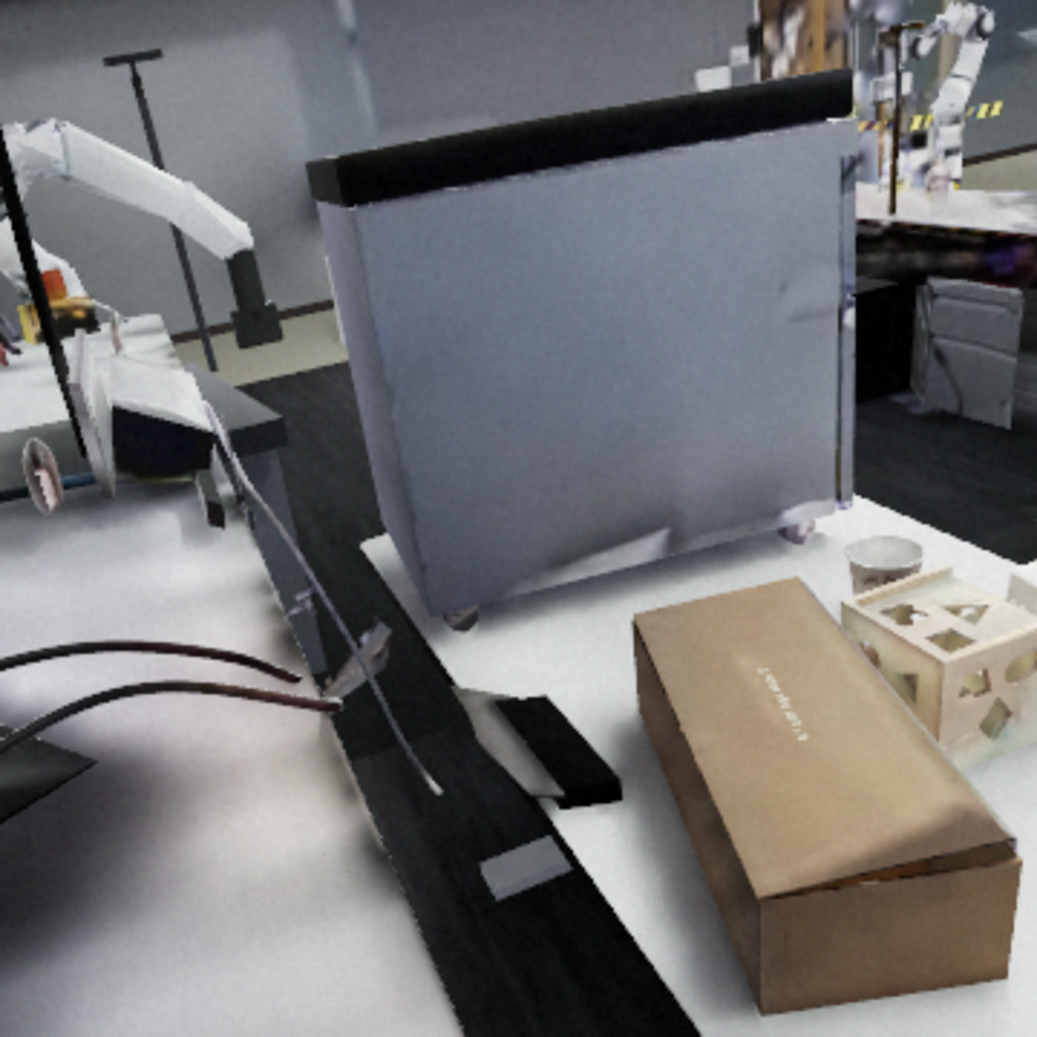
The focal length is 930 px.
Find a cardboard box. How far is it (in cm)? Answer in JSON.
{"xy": [894, 828], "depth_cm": 70.4}
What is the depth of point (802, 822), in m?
0.73
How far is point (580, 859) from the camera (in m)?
0.91
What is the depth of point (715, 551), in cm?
143.3
